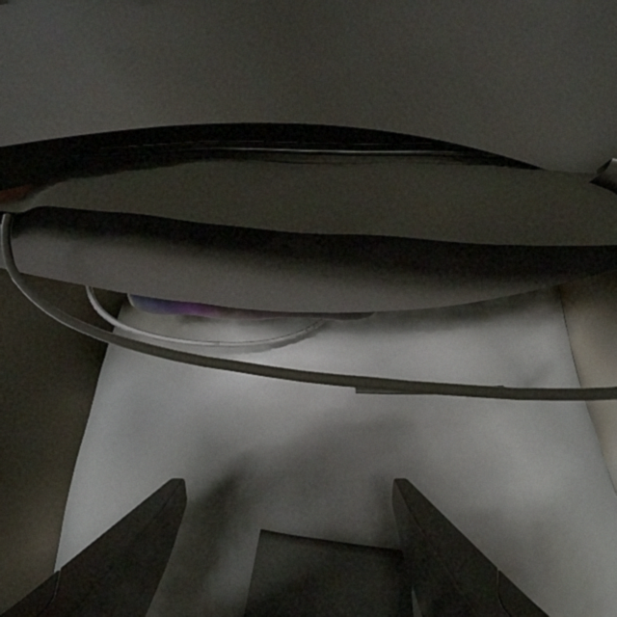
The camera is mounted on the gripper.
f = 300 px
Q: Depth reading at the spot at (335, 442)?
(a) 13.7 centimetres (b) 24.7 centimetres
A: a
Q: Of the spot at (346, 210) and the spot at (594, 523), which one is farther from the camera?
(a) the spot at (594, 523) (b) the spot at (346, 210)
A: a
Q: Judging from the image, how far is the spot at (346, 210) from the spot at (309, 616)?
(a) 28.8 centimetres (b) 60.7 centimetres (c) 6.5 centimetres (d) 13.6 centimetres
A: d
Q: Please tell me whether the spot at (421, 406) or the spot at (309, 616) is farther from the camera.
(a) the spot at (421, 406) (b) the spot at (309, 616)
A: a
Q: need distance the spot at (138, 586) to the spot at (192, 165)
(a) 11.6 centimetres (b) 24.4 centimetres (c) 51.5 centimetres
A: a
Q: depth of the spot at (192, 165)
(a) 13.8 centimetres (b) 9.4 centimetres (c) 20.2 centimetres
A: b
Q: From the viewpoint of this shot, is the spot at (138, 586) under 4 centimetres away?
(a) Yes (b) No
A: b
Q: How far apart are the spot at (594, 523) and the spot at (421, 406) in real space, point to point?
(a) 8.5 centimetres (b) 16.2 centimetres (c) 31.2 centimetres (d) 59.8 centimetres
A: a
